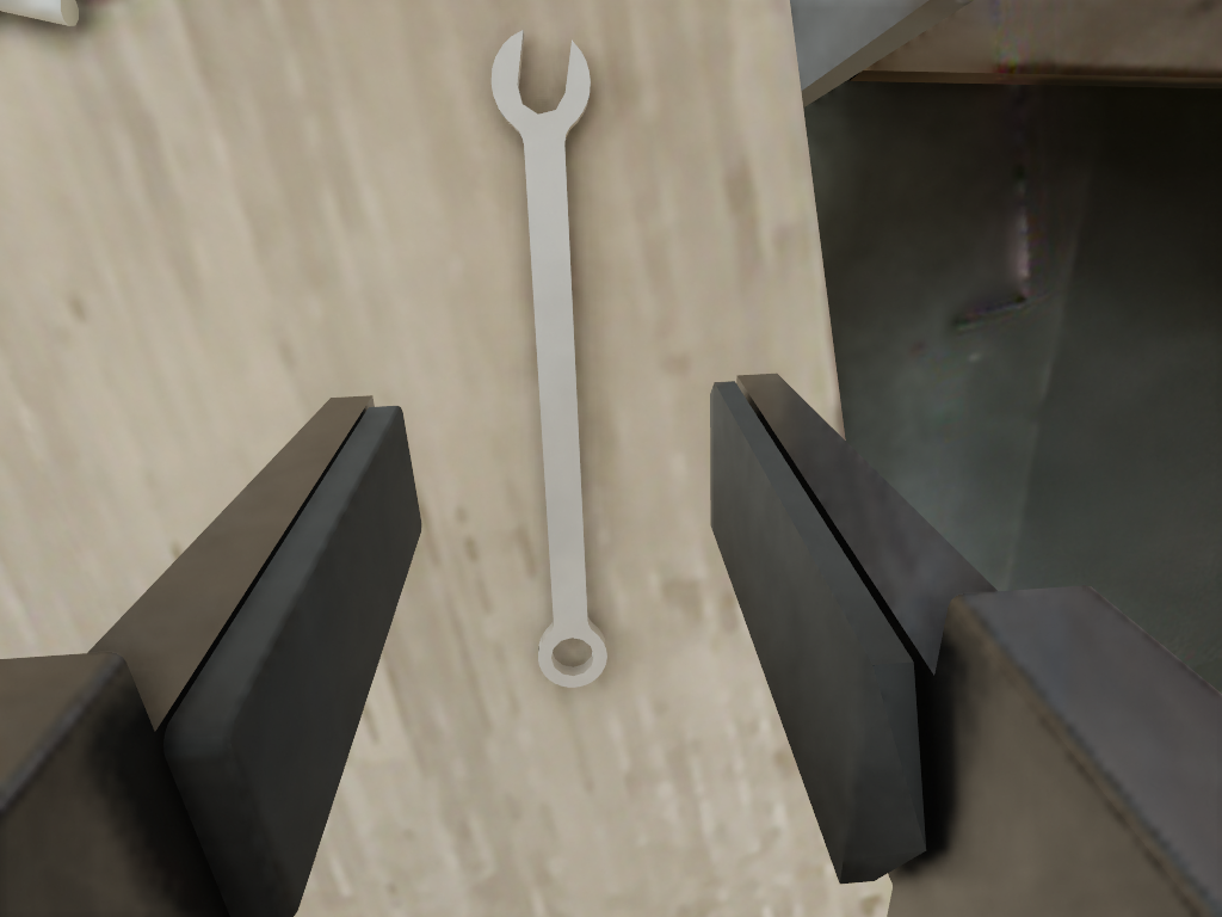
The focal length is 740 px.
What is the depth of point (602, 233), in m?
0.14
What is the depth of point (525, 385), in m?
0.15
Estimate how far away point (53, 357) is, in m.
0.14
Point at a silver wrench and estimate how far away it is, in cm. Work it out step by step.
Location: (548, 279)
Edges: (542, 113), (558, 685)
Span in pixels = √((558 − 542)² + (685 − 113)²) = 572 px
Actual span ≈ 11.4 cm
Distance from the camera = focal length × actual span ÷ span in pixels = 740 × 11.4 ÷ 572 = 14.7 cm
